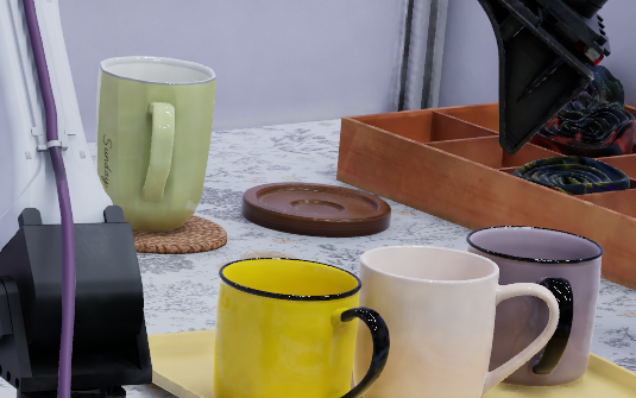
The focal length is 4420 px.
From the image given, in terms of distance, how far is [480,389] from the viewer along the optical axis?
9.147ft

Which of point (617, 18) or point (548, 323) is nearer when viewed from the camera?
point (548, 323)

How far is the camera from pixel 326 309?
2706mm

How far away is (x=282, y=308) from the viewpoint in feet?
8.86

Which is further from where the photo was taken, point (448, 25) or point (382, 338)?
point (448, 25)

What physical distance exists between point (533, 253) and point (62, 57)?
1.526 ft

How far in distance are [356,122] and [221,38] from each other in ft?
0.76

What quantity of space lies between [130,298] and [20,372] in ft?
0.25

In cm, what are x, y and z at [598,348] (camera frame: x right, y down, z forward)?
(18.9, 10.1, 297.8)

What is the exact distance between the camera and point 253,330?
2706 mm

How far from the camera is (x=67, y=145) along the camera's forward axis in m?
2.53

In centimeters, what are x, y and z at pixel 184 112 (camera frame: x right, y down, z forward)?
(-9.4, -6.1, 312.7)

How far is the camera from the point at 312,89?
11.903 feet

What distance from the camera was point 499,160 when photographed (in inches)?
132.48

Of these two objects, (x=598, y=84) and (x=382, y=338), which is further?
(x=598, y=84)

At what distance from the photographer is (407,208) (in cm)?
331.9

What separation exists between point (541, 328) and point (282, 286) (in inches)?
6.95
